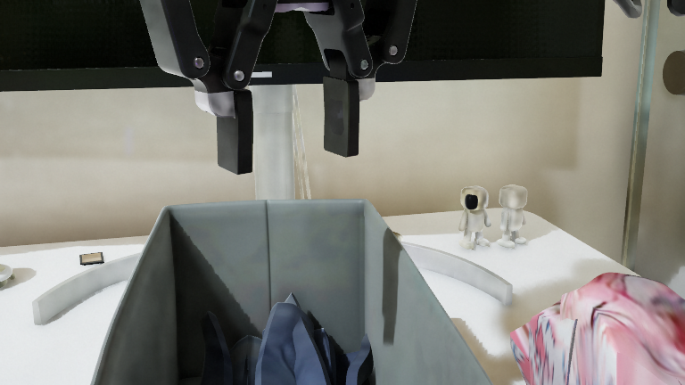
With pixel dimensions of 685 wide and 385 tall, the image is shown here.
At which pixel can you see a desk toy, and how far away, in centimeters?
(515,205), 78.1 centimeters

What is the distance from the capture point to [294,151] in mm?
852

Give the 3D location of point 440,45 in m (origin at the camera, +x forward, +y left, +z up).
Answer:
(0.653, -0.087, 0.131)

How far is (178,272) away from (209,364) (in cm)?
8.2

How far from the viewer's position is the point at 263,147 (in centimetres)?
78.6

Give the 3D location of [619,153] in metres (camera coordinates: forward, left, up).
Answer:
(1.000, -0.376, 0.053)

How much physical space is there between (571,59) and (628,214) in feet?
1.413

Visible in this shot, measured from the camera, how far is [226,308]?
1.703 ft

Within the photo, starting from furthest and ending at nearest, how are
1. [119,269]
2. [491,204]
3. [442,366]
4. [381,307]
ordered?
[491,204] > [119,269] > [381,307] > [442,366]

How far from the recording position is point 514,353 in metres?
0.459

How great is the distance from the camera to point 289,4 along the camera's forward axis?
0.323 meters

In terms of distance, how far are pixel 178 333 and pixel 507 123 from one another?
0.573 m

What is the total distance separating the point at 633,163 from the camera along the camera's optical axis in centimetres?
100.0

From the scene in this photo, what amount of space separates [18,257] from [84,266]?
0.085 metres

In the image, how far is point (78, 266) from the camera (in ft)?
2.488

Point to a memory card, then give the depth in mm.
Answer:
(85, 259), 768 mm

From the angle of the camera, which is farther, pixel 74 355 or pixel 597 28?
pixel 597 28

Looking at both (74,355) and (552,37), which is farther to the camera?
(552,37)

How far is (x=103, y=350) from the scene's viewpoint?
0.295 m
